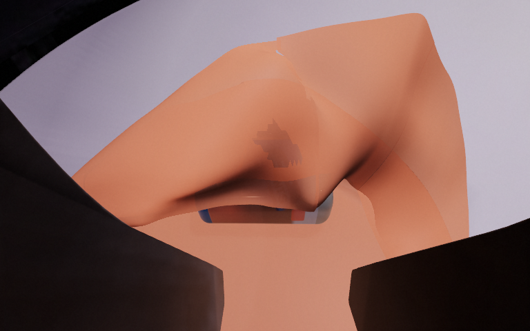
Is the spot at pixel 483,160 found on the right side of the jaws from the camera's view?
A) No
B) Yes
B
Should the jaws be shifted right to match up with the spot at pixel 512,89?
A) No
B) Yes
B
The spot at pixel 488,145 — how far ahead of the fingertips along the approach axis?
A) 36.1 cm
B) 20.0 cm
B
Do we move right or left to line up with the spot at pixel 488,145?
A) right
B) left
A
How much farther forward along the gripper's pointing direction is the spot at pixel 483,160 than the fingertips?
A) 3.5 cm
B) 6.1 cm
C) 18.7 cm
D) 10.7 cm
C
What is the forward (approach-axis) distance from the jaw tips to the spot at pixel 512,89?
A) 39.4 cm
B) 25.6 cm
B
